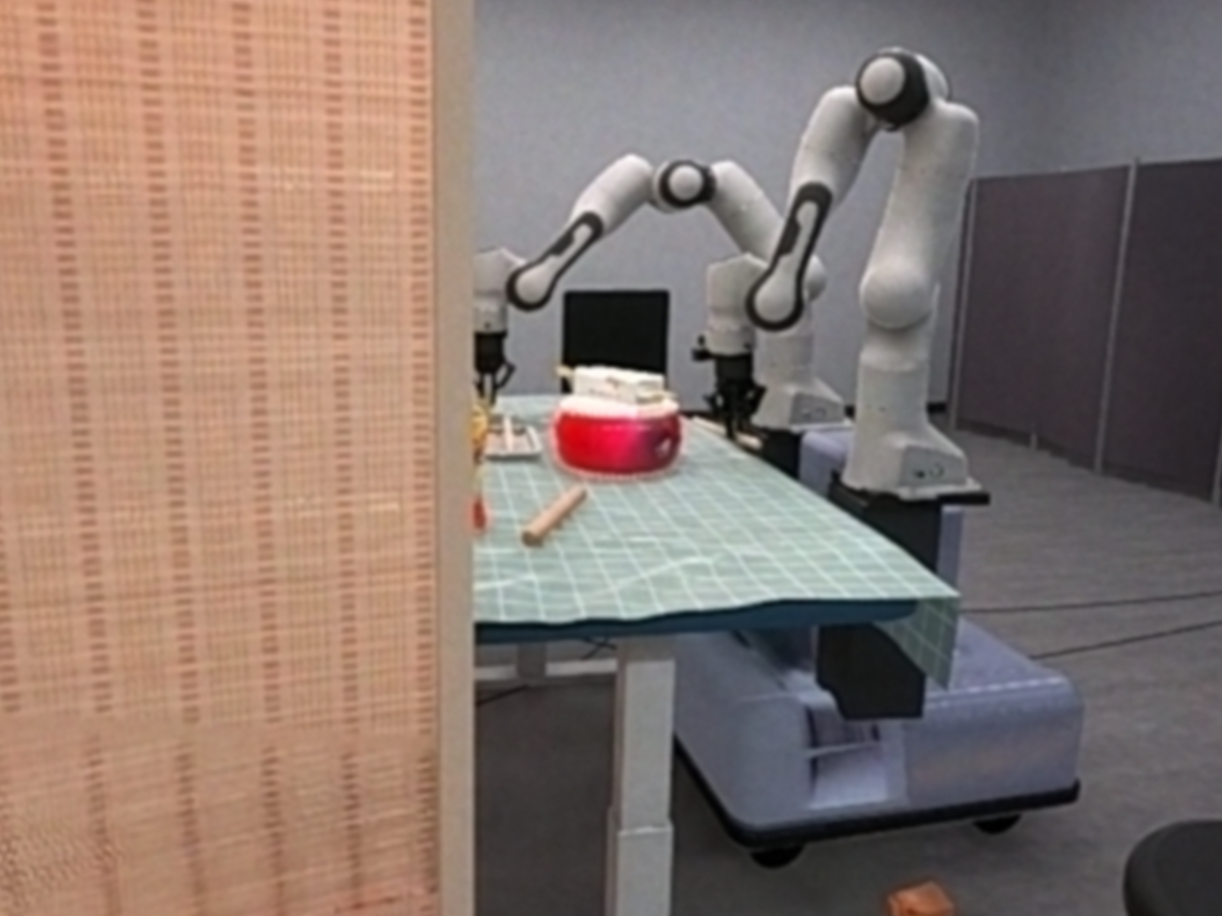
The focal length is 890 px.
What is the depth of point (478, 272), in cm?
192.7
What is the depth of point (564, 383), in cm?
324.7
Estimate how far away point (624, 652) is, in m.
1.197
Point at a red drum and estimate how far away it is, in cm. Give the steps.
Position in the image: (629, 434)
Edge pixels: (554, 438), (681, 438)
Span in pixels = 681 - 554 = 127 px
True span ~ 23.2 cm
Distance = focal length * true span / span in pixels = 890 * 23.2 / 127 = 162.6 cm
